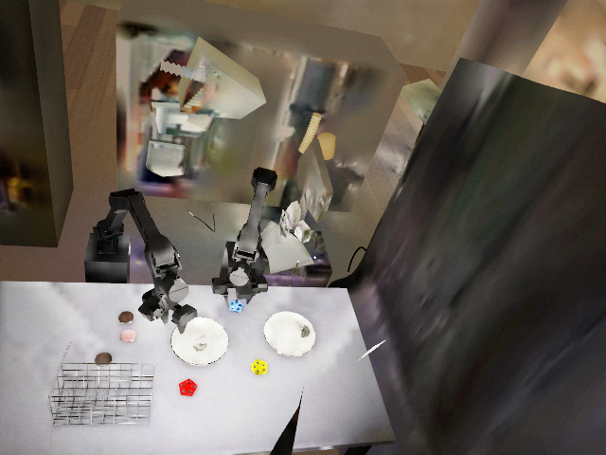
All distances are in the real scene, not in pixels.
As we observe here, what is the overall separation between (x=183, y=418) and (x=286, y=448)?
0.456 m

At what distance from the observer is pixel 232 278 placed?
1.474m

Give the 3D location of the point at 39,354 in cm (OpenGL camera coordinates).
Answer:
(-75.7, -36.3, -137.1)

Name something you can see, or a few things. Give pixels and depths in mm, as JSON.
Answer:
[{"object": "white plate", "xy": [288, 342], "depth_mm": 1607}]

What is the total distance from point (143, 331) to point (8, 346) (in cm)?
36.8

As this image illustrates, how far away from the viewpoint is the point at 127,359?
1.426 m

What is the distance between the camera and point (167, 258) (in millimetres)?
1277

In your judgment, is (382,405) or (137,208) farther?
(382,405)

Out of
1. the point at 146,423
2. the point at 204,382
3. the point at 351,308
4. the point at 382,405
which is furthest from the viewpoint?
the point at 351,308

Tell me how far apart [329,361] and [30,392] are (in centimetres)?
87.9

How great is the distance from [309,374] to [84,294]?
77.5cm

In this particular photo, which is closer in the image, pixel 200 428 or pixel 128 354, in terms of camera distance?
pixel 200 428

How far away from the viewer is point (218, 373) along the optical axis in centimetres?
146.9

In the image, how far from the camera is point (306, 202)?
2.344 meters

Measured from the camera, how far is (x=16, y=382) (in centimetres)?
129.8

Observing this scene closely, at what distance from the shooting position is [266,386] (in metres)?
1.477

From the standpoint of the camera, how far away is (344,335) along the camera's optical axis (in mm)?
1698

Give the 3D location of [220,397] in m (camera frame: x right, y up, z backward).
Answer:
(-0.245, -0.503, -1.412)
